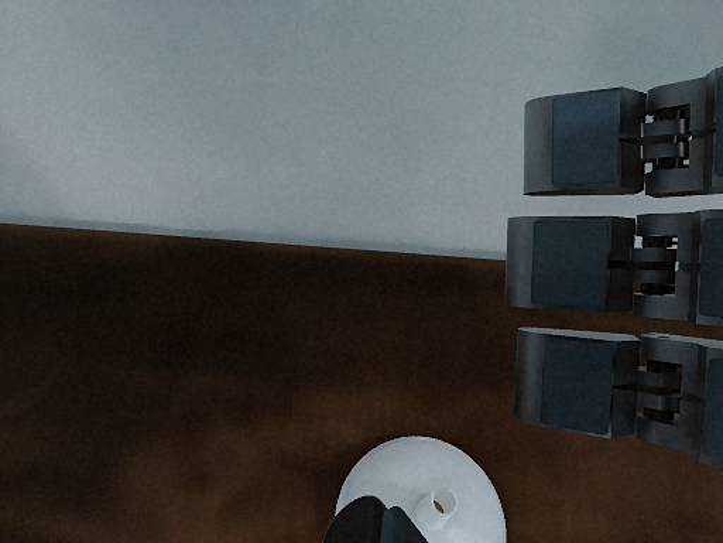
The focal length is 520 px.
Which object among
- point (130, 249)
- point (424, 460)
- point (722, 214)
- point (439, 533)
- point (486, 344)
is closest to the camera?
point (722, 214)

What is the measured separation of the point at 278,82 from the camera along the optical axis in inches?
9.63

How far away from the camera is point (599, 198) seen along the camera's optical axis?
296 millimetres

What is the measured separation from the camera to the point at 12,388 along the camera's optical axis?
286 mm

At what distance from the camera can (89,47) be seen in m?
0.236

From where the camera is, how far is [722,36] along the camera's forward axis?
20.8 centimetres

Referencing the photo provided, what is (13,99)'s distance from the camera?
0.267m

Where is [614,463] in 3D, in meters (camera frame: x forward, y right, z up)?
(0.272, 0.133, -0.101)

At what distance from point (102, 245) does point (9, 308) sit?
6.4cm

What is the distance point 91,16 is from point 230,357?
0.593 ft

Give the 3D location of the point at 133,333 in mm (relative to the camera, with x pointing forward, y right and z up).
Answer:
(304, -134, -36)

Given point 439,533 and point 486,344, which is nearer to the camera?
point 439,533

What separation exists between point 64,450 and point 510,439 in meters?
0.235

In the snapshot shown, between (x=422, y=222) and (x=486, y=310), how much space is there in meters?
0.067

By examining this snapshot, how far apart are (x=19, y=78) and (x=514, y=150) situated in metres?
0.251

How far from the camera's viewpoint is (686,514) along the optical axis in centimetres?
25.9

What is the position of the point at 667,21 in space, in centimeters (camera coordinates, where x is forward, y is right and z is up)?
(20.5, 12.1, 9.9)

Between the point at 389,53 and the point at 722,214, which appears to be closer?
the point at 722,214

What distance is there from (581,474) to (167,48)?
0.952 feet

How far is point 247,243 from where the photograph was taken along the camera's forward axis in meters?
0.339

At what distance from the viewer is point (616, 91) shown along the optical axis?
0.124m

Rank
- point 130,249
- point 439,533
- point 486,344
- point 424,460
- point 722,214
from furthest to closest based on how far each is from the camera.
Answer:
point 130,249
point 486,344
point 424,460
point 439,533
point 722,214

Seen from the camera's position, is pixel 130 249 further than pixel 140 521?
Yes
